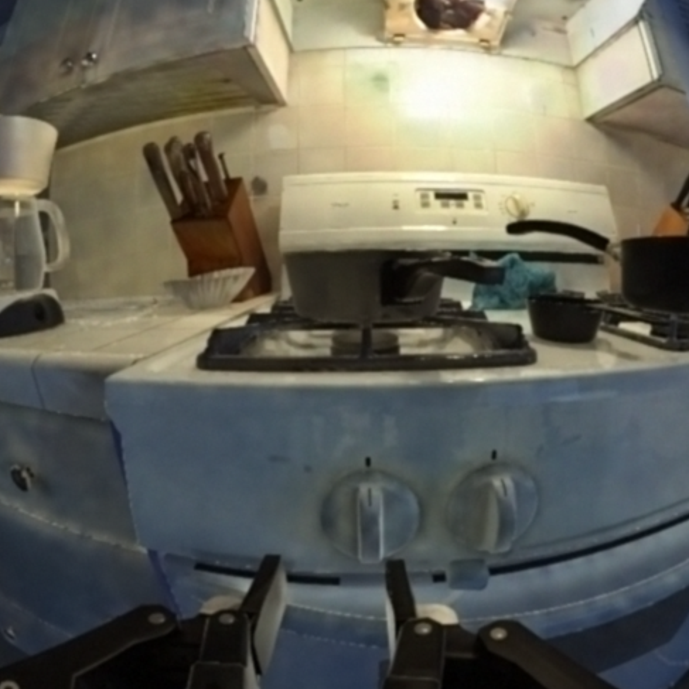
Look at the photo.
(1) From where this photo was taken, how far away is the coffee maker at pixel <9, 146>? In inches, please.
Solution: Measured from the camera, the coffee maker at pixel <9, 146> is 12.4 inches away.
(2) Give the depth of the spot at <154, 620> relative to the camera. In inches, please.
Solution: In this image, the depth of the spot at <154, 620> is roughly 2.8 inches.
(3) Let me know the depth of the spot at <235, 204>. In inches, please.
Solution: In camera coordinates, the spot at <235, 204> has a depth of 23.1 inches.
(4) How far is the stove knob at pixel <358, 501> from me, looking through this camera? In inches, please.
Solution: From the lens, the stove knob at pixel <358, 501> is about 7.5 inches away.
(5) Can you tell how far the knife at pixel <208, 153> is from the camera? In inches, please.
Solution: The z-distance from the camera to the knife at pixel <208, 153> is 19.6 inches.
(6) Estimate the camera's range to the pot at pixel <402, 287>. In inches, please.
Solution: Relative to the camera, the pot at pixel <402, 287> sits at a depth of 10.8 inches.
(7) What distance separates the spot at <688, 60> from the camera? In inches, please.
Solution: The camera is separated from the spot at <688, 60> by 14.9 inches.
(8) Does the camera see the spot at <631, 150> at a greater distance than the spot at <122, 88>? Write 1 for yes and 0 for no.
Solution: 1
